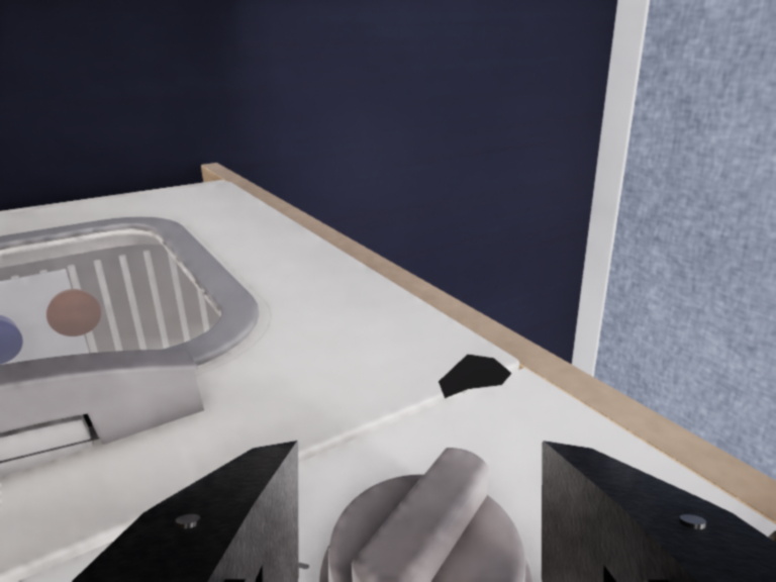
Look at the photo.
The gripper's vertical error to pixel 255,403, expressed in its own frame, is 3mm up.
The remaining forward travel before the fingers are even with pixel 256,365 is 90mm.
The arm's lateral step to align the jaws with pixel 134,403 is 76mm to the left.
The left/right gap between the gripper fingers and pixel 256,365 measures 51mm to the left.
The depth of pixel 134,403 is 154mm.
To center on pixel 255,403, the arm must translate left.
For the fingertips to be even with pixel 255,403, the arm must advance 70mm.
